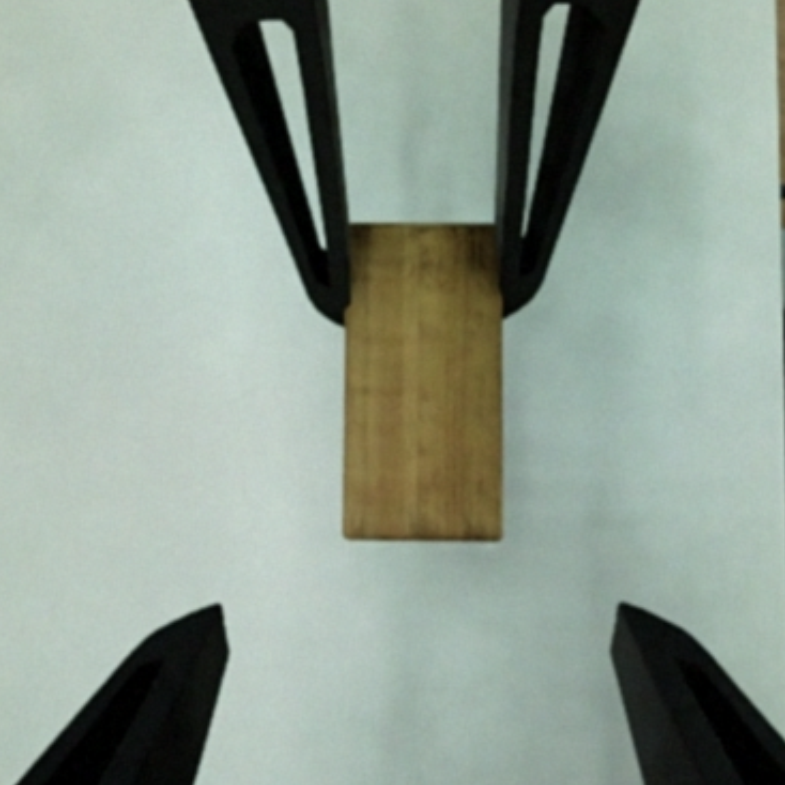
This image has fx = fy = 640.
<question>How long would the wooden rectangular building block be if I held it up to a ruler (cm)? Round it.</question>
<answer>6 cm</answer>
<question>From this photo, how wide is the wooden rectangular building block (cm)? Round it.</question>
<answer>3 cm</answer>
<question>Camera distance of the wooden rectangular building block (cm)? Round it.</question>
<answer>12 cm</answer>
